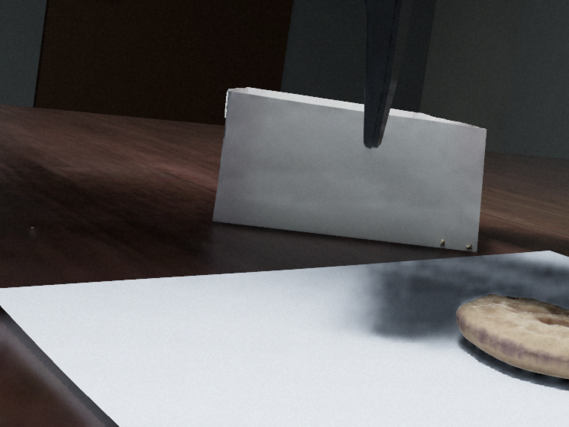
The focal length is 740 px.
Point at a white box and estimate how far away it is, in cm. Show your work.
Pixel: (281, 173)
Endpoints: (221, 153), (482, 183)
Span in pixels = √((482 - 221)² + (183 - 153)²) = 263 px
Physical span ≈ 10.0 cm
Distance = focal length · physical span / span in pixels = 740 · 10.0 / 263 = 28.1 cm
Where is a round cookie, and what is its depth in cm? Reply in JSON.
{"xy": [566, 339], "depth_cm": 15.4}
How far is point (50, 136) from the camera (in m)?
0.46
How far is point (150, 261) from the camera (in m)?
0.21
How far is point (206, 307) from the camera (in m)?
0.17
